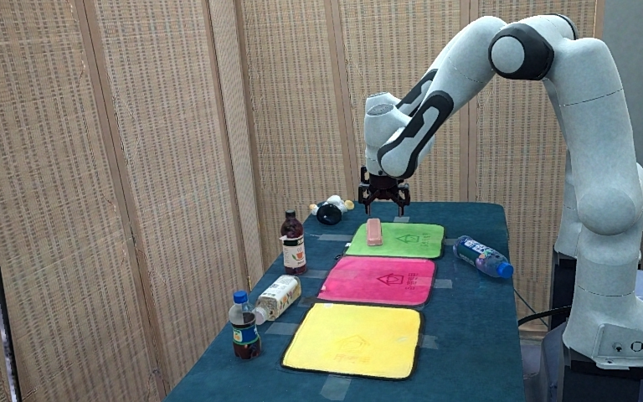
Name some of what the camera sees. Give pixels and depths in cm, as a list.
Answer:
- dark drink bottle [246,320]: 122.6 cm
- blue drink bottle [475,256]: 157.3 cm
- pink cloth [353,280]: 158.0 cm
- yellow cloth [398,329]: 132.6 cm
- green cloth [425,234]: 187.4 cm
- dark brown bottle [294,254]: 163.3 cm

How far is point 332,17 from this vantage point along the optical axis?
2404 millimetres

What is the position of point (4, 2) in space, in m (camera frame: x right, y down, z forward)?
(-0.788, -0.492, 1.402)

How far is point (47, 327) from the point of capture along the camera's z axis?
1.584 m

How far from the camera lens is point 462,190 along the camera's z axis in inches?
96.28

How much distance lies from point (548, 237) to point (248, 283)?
4.299 ft

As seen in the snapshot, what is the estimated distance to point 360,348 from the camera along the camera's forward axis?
1.261 m

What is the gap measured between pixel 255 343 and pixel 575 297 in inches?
27.09

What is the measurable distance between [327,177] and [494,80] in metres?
0.863

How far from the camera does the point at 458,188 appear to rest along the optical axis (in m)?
2.455

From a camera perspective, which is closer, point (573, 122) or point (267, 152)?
point (573, 122)

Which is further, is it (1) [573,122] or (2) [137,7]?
(2) [137,7]

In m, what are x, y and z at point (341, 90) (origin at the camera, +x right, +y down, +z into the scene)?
(0.088, -0.494, 2.509)

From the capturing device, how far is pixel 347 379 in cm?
116.6

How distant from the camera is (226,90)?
7.282ft

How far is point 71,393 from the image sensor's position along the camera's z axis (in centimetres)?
167.7

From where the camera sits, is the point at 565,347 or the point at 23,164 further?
the point at 23,164

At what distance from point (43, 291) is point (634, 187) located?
146.7 cm
